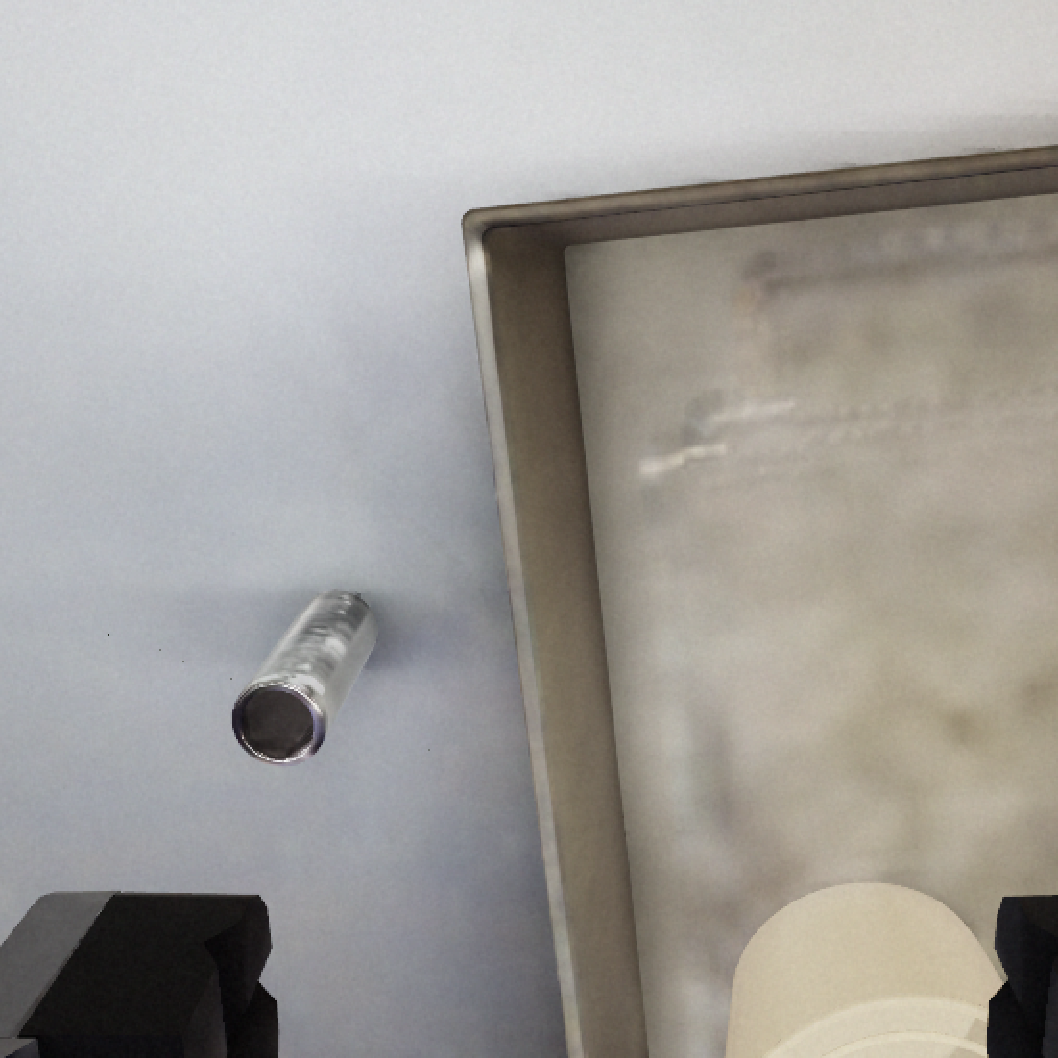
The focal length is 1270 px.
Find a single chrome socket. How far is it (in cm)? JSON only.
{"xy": [338, 621], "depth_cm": 25.7}
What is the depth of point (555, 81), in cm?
24.4
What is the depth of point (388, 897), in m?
0.295
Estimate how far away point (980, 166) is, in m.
0.200
